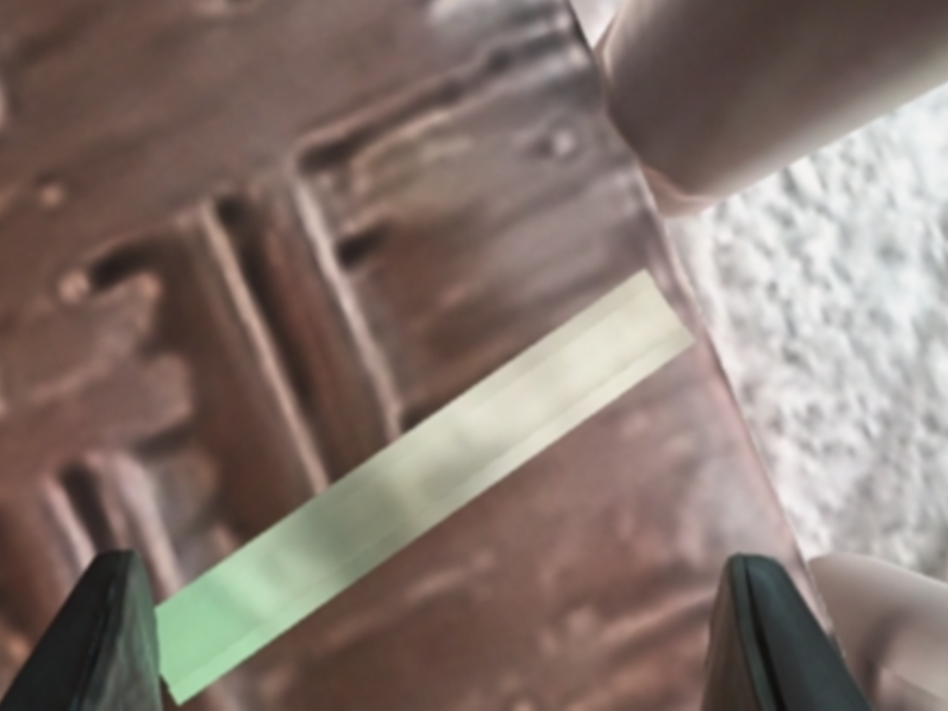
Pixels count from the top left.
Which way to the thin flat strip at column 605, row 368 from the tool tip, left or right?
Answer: Right
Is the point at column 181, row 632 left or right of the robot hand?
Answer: Left
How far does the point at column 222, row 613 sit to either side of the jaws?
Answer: 0.7in to the left
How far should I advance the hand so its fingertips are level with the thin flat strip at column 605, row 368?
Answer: ~0.9in
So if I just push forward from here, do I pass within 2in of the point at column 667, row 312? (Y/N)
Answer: Y
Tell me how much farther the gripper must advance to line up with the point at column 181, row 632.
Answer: ~0.2in
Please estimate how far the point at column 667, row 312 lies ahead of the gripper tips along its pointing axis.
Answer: ~1.1in
